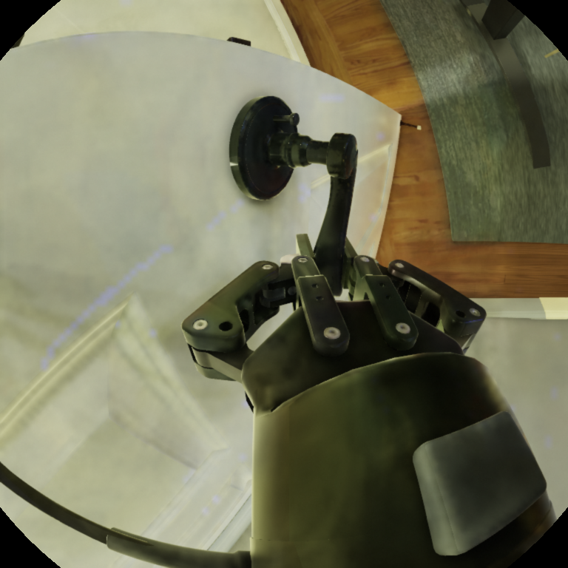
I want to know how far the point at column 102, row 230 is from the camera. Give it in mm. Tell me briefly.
The camera is 70 millimeters from the point at column 102, row 230.
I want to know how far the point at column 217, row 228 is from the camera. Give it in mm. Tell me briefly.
The camera is 125 millimeters from the point at column 217, row 228.
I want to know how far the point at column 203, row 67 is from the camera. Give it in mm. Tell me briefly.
The camera is 74 millimeters from the point at column 203, row 67.
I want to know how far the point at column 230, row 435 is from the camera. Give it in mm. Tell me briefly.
The camera is 235 millimeters from the point at column 230, row 435.
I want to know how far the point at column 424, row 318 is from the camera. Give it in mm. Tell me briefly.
The camera is 115 millimeters from the point at column 424, row 318.
